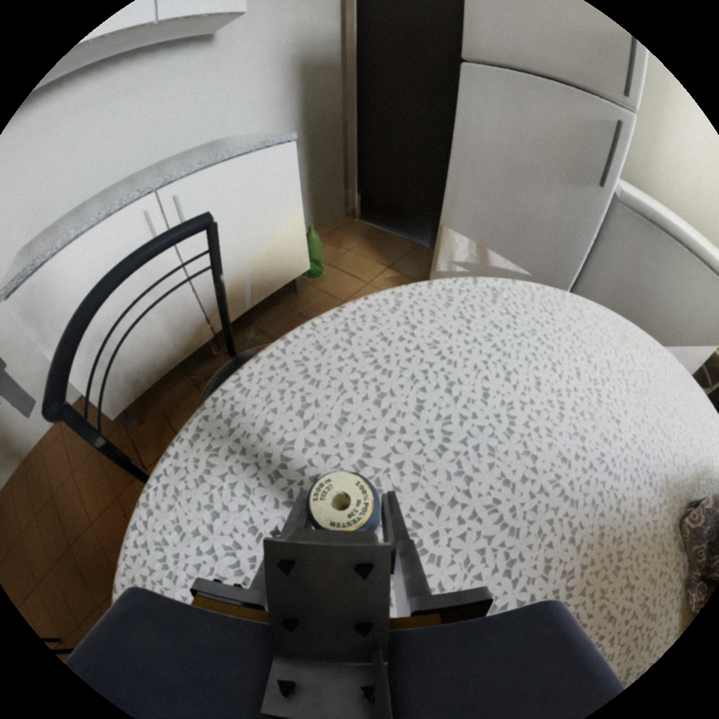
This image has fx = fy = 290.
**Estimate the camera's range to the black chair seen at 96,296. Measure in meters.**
approx. 0.299 m

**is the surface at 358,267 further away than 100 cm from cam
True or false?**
true

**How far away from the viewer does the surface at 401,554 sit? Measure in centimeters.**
approx. 9.6 cm

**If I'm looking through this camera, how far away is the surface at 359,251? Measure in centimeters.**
approx. 184.0 cm

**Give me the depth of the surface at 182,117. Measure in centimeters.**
approx. 86.1 cm

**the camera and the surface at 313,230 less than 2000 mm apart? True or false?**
true

